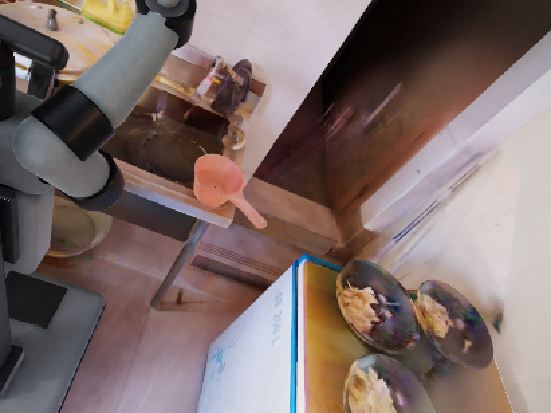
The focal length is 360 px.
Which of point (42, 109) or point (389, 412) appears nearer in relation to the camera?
point (42, 109)

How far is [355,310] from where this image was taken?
915 millimetres

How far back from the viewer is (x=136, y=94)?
47.3 centimetres

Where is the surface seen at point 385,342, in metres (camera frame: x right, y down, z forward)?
(0.267, 0.337, 0.932)

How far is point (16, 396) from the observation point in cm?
99.0

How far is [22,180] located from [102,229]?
110.1 cm

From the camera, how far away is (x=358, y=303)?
3.056 ft

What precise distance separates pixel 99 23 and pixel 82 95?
0.842 m

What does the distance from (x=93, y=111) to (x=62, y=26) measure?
588mm

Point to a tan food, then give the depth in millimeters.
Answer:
[358, 301], 934 millimeters

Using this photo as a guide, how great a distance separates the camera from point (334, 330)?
2.939 feet

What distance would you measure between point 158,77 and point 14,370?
1.037 meters

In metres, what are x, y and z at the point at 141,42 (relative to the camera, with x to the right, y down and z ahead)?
(-0.186, -0.227, 0.466)

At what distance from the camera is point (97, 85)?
43.2cm

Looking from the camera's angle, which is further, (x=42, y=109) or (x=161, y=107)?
(x=161, y=107)

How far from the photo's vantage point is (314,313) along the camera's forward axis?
2.944ft

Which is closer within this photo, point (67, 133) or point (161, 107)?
point (67, 133)

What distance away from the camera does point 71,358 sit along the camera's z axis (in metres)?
1.115
